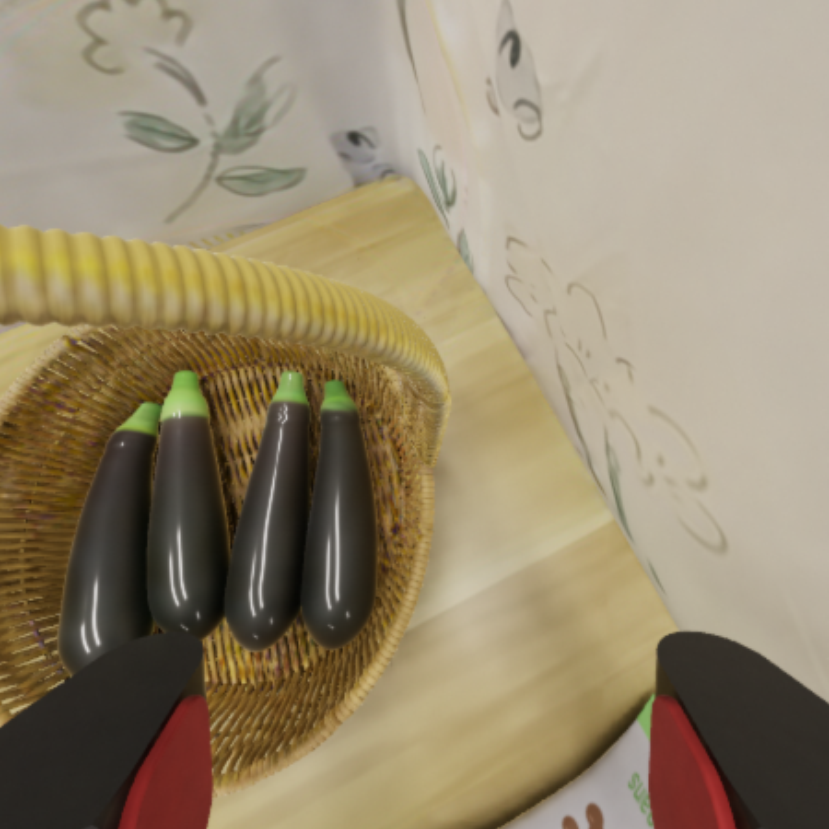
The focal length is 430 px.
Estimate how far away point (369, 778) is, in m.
0.260
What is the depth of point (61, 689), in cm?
9.1
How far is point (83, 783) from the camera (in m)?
0.071
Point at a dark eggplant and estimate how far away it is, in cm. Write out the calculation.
Position in the image: (268, 594)
Edges: (257, 652), (286, 370)
Apparent size = √((286 - 257)² + (652 - 370)²) = 283 px
Physical size ≈ 16.1 cm
Depth = focal length × physical size / apparent size = 430 × 16.1 / 283 = 24.5 cm
